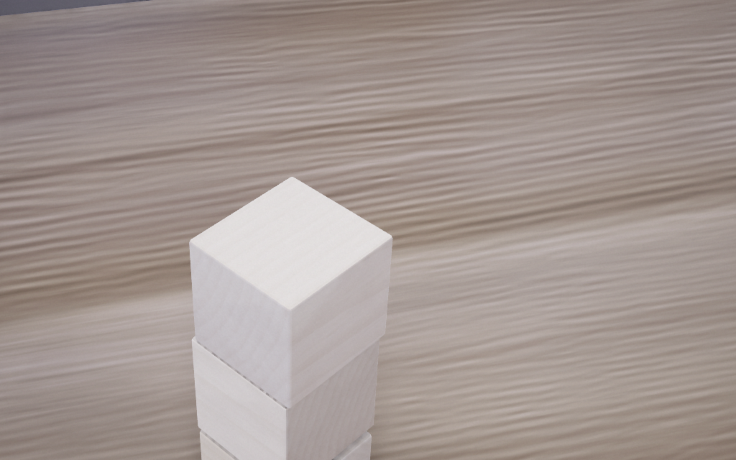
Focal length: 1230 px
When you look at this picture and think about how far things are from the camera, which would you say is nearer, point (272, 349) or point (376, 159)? The nearer one is point (272, 349).
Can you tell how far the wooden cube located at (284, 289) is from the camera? It's roughly 9.4 inches from the lens.
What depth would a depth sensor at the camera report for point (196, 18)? Estimated at 19.1 inches.
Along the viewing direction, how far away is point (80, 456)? Somewhere near 12.6 inches.
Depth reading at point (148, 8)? It's 19.3 inches away.
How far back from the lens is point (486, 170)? The camera is 16.5 inches from point (486, 170).
